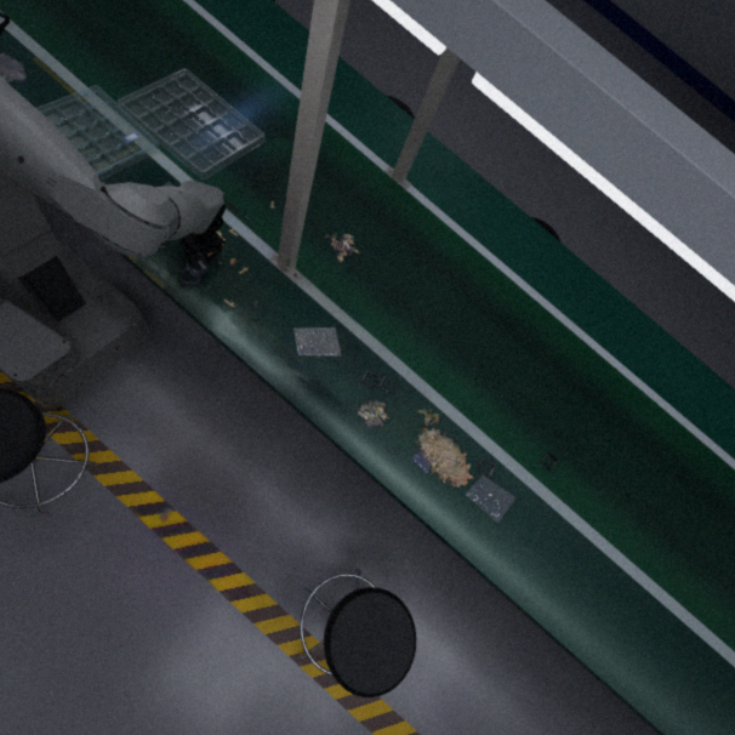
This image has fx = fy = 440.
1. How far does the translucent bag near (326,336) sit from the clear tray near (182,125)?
approx. 0.92 metres
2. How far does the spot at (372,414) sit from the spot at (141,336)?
approx. 1.17 metres
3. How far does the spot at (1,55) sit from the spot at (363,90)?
approx. 1.25 metres
